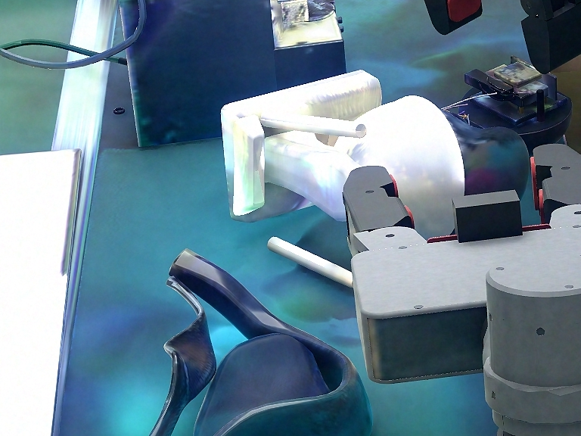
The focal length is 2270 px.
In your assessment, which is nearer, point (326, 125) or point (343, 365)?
point (343, 365)

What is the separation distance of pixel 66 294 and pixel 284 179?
0.196 meters

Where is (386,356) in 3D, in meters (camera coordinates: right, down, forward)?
(0.056, 0.080, 1.317)

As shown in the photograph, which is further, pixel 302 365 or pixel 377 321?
pixel 302 365

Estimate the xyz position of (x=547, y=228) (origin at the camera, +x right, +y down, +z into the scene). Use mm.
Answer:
(161, 7, 1417)

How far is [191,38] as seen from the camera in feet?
6.456

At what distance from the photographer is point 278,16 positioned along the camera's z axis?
2.040 metres

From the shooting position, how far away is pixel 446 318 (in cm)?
131.1

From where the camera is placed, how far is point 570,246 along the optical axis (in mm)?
1380

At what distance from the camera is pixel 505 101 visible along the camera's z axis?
6.339ft

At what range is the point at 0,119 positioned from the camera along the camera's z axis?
6.858ft

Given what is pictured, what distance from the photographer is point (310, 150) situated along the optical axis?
178.1cm

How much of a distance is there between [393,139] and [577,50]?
0.211m

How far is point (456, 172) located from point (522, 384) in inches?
24.75

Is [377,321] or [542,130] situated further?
[542,130]

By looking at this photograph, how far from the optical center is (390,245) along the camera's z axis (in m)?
1.425

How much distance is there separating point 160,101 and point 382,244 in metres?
0.604
